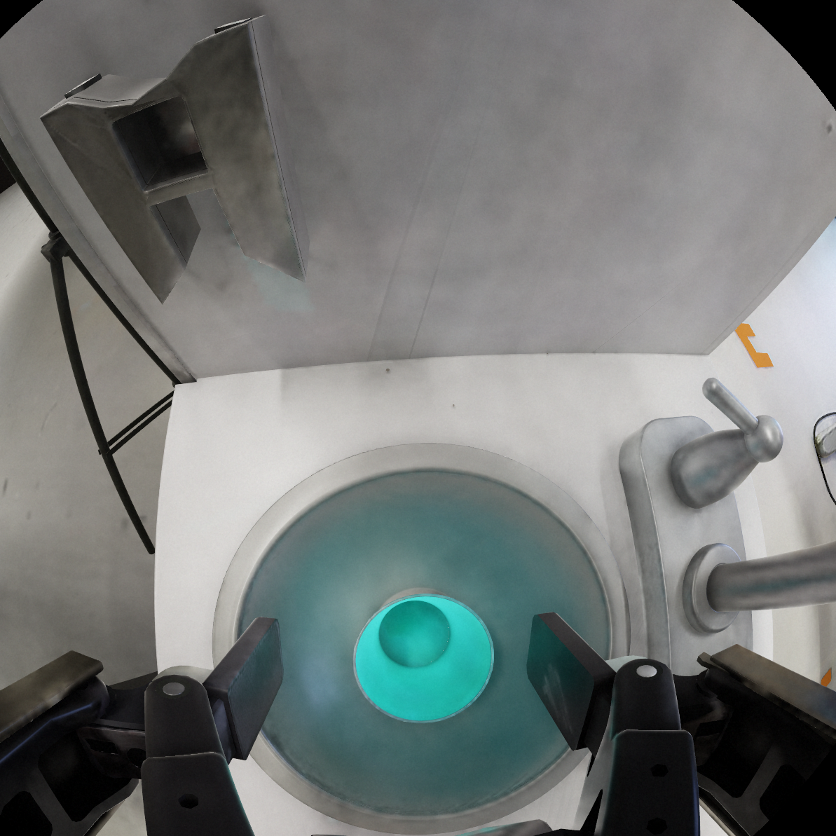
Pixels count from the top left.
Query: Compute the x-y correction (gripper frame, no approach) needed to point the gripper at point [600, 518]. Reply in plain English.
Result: The alignment correction needed for point [600, 518] in the gripper's frame is 8.2 cm right and 2.7 cm up.
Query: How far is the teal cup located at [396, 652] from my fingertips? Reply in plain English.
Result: The distance separating the teal cup located at [396, 652] from the fingertips is 8.6 cm.
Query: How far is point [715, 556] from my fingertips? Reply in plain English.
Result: The distance separating point [715, 556] from the fingertips is 12.7 cm.
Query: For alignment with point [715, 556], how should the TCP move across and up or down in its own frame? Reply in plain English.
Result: The sideways and vertical offset from the gripper's axis to point [715, 556] is 12.6 cm right and 1.1 cm up.
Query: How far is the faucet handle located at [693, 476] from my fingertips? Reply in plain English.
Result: The distance separating the faucet handle located at [693, 476] from the fingertips is 12.0 cm.
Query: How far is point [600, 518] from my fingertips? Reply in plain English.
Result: The distance separating point [600, 518] from the fingertips is 9.4 cm.
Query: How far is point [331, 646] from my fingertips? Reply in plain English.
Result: The distance separating point [331, 646] from the fingertips is 8.5 cm.
